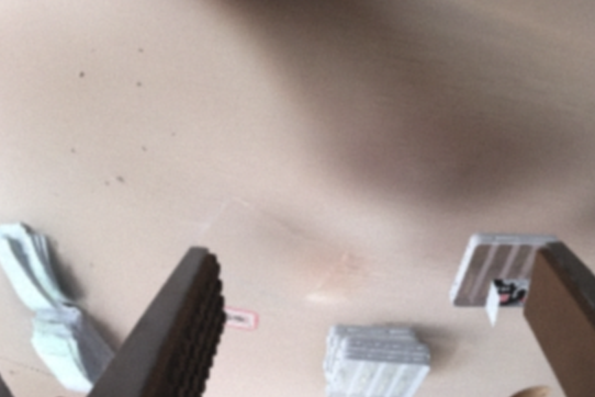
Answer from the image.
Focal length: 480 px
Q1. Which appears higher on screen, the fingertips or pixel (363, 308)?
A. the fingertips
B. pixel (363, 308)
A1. A. the fingertips

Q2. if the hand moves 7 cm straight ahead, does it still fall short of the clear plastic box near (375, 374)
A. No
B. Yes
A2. B. Yes

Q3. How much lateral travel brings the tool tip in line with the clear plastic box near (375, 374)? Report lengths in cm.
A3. 1.7 cm right

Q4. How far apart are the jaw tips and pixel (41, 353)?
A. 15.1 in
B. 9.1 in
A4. A. 15.1 in

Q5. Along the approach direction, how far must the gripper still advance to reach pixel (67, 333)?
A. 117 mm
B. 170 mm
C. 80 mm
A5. B. 170 mm

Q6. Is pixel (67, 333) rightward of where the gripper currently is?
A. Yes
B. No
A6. B. No

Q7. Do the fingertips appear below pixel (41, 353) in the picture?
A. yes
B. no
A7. B. no

